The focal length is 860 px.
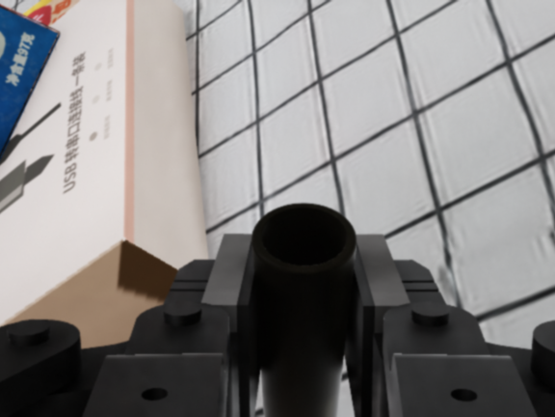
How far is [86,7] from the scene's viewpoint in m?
0.464

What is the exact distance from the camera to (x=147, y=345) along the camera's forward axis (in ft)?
0.341

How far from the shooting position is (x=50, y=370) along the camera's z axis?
101 mm

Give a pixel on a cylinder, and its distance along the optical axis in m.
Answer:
(295,267), 0.125 m

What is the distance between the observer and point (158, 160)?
14.69 inches

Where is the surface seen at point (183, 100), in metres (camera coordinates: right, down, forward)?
(-0.046, -0.053, 0.427)

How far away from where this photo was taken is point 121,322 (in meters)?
0.360

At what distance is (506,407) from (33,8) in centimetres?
57.3

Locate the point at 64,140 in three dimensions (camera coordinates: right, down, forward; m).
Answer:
(-0.098, -0.031, 0.399)

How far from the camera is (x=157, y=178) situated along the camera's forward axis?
36.5 centimetres

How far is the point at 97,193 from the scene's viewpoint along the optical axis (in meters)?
0.354

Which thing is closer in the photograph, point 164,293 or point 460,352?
point 460,352

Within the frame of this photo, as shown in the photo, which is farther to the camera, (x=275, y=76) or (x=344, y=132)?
(x=275, y=76)

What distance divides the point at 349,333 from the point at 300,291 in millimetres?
19

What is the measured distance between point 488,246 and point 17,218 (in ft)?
0.714

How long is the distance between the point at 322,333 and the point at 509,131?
7.03 inches

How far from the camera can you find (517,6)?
12.60 inches

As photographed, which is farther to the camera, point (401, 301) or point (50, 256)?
point (50, 256)
